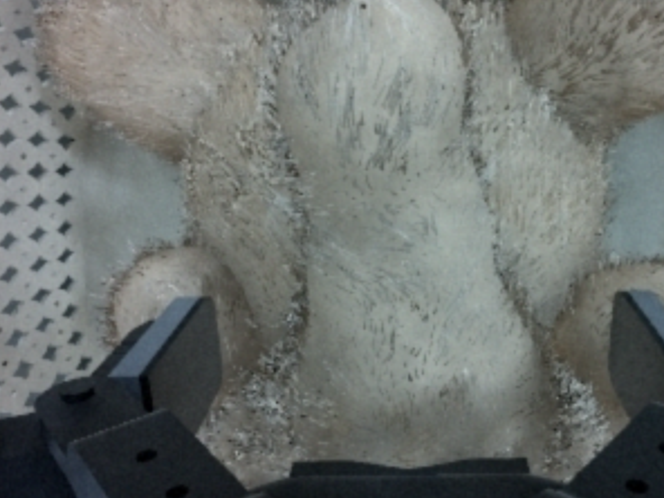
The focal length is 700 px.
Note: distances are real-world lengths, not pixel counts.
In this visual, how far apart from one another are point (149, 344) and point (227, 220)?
6.9 centimetres

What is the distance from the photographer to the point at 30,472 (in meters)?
0.107

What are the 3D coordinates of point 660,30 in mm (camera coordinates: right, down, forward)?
(81, -54, 165)

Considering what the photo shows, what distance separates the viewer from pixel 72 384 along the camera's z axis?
11.1 centimetres

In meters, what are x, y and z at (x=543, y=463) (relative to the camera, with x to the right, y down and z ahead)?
(0.046, 0.046, 0.146)

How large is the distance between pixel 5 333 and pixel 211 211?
9.2cm

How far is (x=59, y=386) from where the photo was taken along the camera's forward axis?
0.114m

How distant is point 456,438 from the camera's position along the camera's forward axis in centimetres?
13.0

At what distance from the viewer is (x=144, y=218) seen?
0.281m

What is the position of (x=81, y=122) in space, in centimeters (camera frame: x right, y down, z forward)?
(-8.9, -4.5, 26.7)

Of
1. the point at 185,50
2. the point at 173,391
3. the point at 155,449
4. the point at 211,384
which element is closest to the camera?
the point at 155,449

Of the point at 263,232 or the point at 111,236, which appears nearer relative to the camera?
the point at 263,232

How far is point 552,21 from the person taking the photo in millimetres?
175

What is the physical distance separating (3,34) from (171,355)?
5.41 inches

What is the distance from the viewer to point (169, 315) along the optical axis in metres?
0.141

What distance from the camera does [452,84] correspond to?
0.344ft

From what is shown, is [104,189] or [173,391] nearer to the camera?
[173,391]

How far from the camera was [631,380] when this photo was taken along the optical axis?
0.427ft

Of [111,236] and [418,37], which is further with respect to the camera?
[111,236]

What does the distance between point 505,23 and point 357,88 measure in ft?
0.355

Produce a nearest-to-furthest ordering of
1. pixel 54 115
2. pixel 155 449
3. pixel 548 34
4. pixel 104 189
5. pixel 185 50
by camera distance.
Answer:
pixel 155 449 → pixel 548 34 → pixel 185 50 → pixel 54 115 → pixel 104 189

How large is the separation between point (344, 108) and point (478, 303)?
0.150 feet

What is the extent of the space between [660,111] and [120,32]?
0.148m
